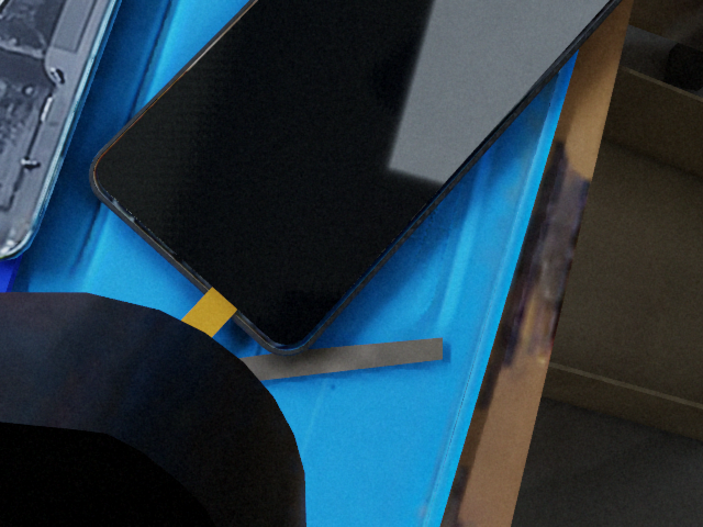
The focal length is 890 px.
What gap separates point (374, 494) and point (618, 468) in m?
0.820

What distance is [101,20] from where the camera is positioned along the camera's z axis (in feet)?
0.811

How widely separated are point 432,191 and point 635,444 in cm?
83.6

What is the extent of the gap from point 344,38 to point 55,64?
0.080m

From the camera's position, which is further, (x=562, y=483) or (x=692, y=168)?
(x=562, y=483)

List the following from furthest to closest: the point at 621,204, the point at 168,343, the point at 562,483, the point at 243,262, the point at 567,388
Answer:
the point at 562,483 > the point at 621,204 > the point at 567,388 > the point at 243,262 > the point at 168,343

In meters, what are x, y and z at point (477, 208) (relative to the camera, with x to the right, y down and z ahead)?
(0.036, -0.016, 0.252)

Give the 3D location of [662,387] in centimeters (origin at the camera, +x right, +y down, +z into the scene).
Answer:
(30.0, 11.9, 85.6)

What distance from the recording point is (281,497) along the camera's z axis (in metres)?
0.021

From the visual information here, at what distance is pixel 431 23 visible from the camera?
248 millimetres

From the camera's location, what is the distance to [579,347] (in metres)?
0.857

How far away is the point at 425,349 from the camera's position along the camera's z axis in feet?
0.792

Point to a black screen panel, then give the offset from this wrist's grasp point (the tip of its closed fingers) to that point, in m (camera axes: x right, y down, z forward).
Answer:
(402, 104), offset (0.016, -0.049, 0.140)

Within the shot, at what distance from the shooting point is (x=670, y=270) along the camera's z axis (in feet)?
2.870

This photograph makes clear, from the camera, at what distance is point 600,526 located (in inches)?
38.37

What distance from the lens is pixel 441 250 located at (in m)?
0.249

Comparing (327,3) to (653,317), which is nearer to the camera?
(327,3)

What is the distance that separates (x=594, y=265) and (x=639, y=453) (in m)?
0.255
